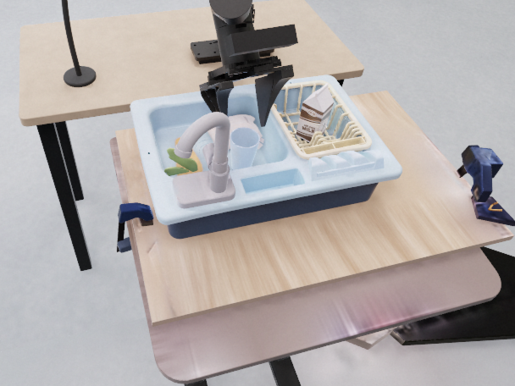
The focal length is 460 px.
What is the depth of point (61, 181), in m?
1.137
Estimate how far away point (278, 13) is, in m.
1.293
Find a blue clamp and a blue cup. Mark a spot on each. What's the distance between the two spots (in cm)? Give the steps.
Blue clamp: at (480, 160), depth ≈ 75.7 cm
Blue cup: at (251, 139), depth ≈ 75.4 cm
Gap in the image plane ≈ 38.2 cm
Depth gap = 75.7 − 75.4 = 0.3 cm
Distance = √(gap in the image plane² + depth gap²) = √(38.2² + 0.3²) = 38.2 cm
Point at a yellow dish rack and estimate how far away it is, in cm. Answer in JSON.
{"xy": [320, 142], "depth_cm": 77.1}
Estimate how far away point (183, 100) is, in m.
0.817
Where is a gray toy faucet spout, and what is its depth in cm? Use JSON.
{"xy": [222, 132], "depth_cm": 57.4}
